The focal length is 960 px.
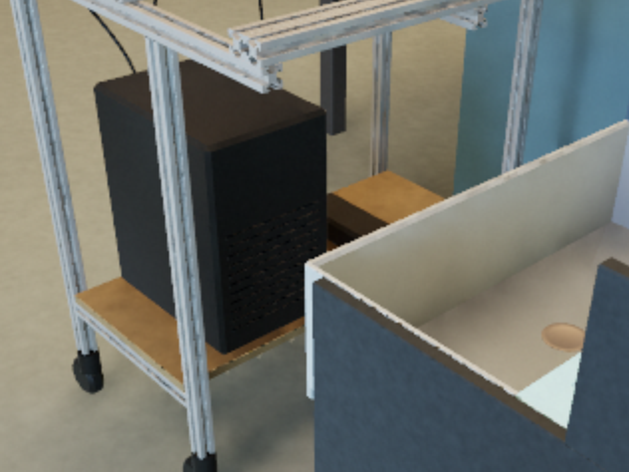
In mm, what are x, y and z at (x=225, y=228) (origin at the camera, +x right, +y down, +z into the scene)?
(-92, -7, 1020)

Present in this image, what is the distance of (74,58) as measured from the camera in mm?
2406

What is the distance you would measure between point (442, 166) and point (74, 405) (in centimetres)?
92.1

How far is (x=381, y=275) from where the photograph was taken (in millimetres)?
625

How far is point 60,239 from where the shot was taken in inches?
46.48

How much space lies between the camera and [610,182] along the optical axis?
77.9 cm

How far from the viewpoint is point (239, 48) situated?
2.472 ft

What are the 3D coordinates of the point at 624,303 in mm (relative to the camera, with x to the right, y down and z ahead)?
(127, 28, 383)

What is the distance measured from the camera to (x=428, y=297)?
67.1 centimetres

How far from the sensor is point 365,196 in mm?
1436

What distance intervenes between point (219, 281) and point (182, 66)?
27.3 cm

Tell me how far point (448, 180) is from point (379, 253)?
1270 mm

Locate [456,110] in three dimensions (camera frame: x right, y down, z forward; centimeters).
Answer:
(32.0, -28.0, 215.4)

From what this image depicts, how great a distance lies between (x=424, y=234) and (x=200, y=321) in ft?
1.390

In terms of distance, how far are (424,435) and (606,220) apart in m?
0.357

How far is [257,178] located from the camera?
1.023m

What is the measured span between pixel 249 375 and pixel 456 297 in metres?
0.693

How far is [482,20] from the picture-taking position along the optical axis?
887 mm
